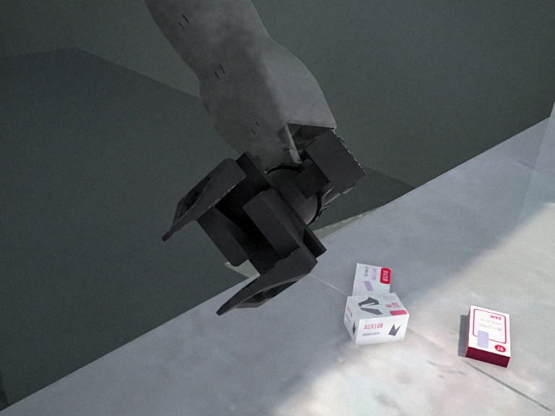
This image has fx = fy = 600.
depth of the small white box near 377,312
Answer in a sentence.
The z-distance from the camera to the small white box near 377,312 is 570mm.
is the staple box near 486,324 more distant from the lens than the spot at 277,188
Yes
Find the distance between the spot at 233,208 and the camera. Answer in a sentence.
The image puts the spot at 233,208 at a depth of 501mm.
